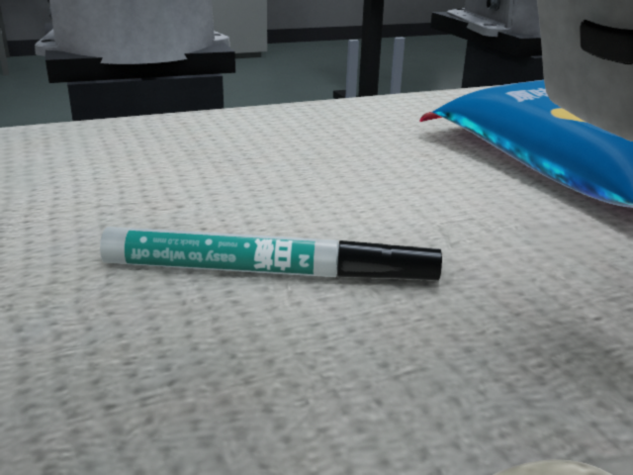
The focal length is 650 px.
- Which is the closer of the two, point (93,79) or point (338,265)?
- point (338,265)
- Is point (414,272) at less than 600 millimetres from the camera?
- yes
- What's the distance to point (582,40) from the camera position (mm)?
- approx. 193 millimetres
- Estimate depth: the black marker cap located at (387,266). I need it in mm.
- approx. 275 millimetres
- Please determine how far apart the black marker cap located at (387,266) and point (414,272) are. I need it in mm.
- approx. 12 millimetres
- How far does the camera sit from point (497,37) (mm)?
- approx. 773 millimetres
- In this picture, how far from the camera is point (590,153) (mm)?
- approx. 353 millimetres
